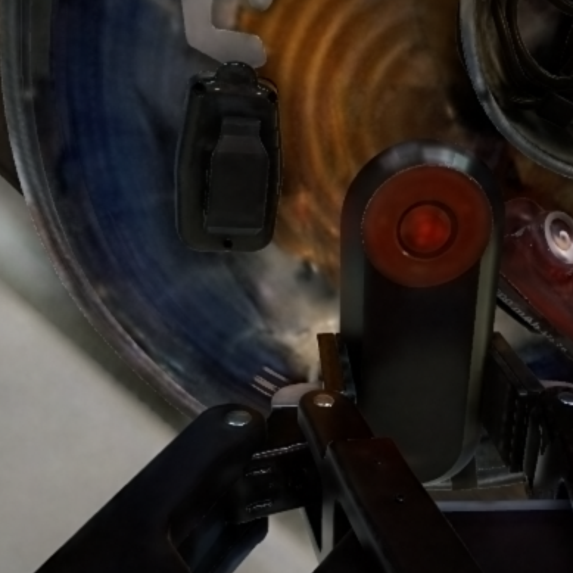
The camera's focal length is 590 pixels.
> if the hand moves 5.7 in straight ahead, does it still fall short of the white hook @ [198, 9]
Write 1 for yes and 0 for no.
0
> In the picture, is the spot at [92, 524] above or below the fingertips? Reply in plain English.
The spot at [92, 524] appears below the fingertips in the picture.
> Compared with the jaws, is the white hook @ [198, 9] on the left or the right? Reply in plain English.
That's left.
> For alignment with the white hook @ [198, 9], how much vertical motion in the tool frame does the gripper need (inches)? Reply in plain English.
Go 3.8 in up.
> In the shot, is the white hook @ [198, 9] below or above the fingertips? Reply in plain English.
The white hook @ [198, 9] appears above the fingertips in the shot.
